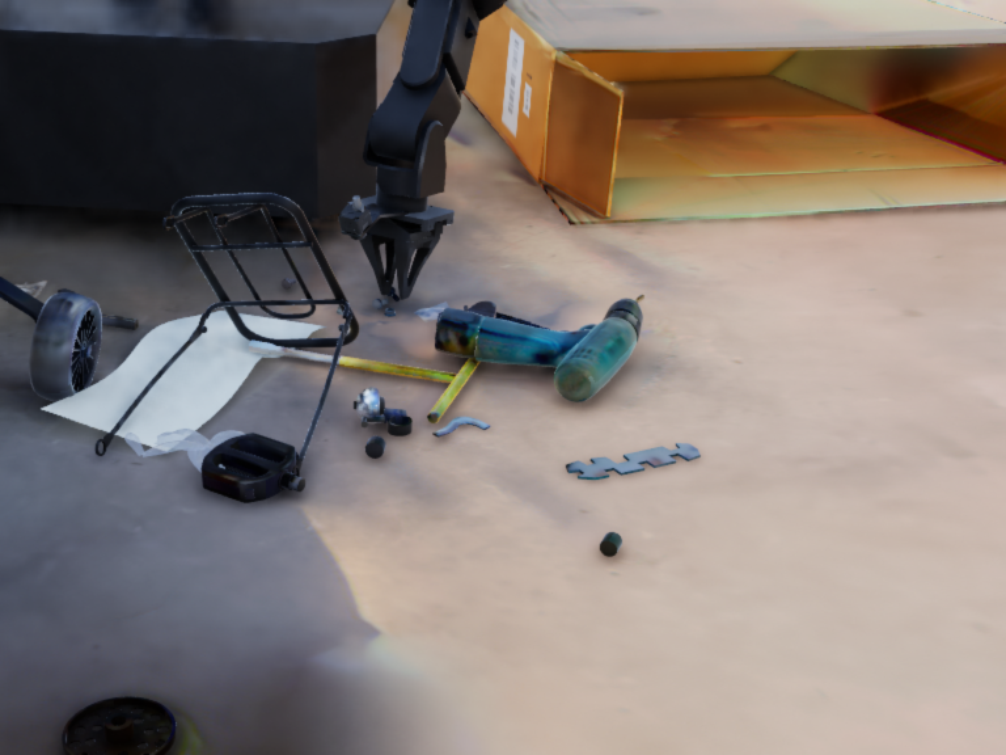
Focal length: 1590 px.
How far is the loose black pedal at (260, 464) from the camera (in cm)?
136.7
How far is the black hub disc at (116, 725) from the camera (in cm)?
105.5
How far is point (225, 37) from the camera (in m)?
1.812
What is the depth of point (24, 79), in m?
1.833
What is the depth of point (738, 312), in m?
1.784
